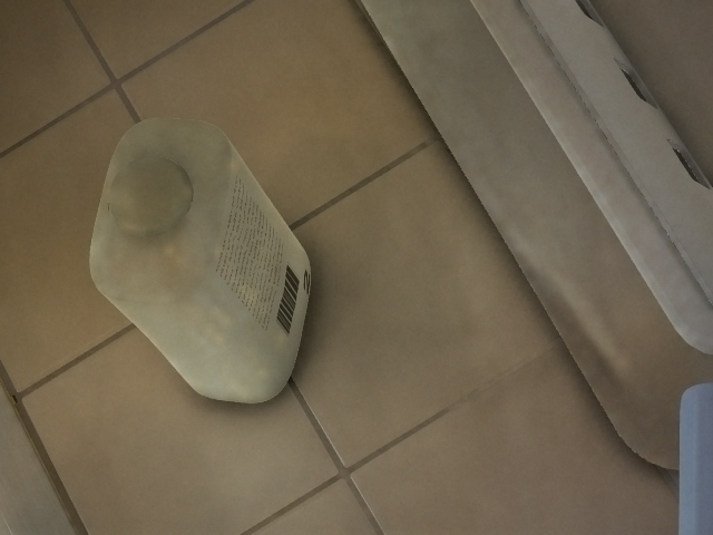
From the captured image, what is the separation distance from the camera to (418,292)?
0.940 m

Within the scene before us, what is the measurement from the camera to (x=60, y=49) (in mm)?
1026

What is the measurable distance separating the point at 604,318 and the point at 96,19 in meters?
0.289

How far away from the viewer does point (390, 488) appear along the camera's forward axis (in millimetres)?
911

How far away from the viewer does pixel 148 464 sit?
37.02 inches

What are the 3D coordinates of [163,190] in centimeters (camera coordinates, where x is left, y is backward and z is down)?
(7.3, -82.0, -2.9)

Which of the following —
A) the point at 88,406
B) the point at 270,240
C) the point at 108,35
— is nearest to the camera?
the point at 270,240

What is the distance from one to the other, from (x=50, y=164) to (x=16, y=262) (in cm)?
4.9

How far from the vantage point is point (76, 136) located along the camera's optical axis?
1.007m

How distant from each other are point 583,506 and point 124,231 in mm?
222

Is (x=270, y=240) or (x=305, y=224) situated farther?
(x=305, y=224)

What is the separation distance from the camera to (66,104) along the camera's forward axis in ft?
3.330

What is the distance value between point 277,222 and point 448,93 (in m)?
0.112

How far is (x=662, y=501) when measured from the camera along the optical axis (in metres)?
0.883

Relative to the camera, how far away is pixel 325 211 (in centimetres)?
96.5

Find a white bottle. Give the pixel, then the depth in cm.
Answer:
[166, 224], 81.7 cm

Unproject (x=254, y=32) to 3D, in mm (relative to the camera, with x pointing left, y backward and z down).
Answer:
(47, -1005, -108)

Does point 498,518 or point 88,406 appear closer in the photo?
point 498,518
